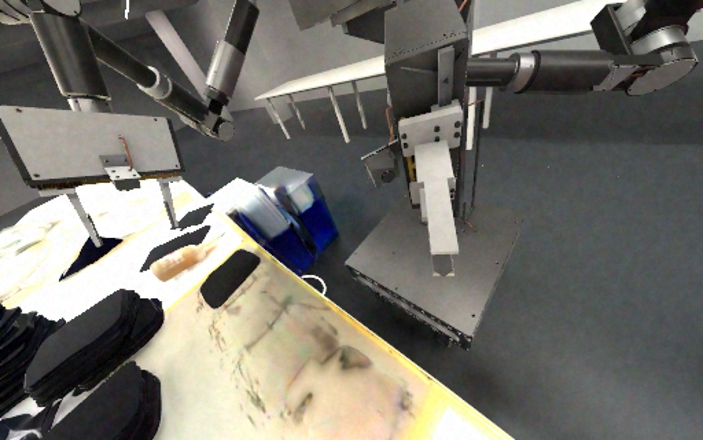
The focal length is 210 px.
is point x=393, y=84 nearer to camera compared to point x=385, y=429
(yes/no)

Yes.

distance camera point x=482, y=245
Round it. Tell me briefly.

By my estimate, point x=482, y=245 is 76 cm from the camera.

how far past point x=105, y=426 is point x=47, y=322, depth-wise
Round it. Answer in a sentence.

The camera's distance to point x=47, y=322 is greater than its distance to point x=105, y=426 by 20 cm.

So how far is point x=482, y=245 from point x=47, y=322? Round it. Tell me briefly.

Straight-line distance, point x=482, y=245 to point x=47, y=322: 121 cm.

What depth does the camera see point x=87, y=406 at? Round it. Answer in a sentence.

From the viewpoint of this photo, point x=87, y=406 is 30 cm away.

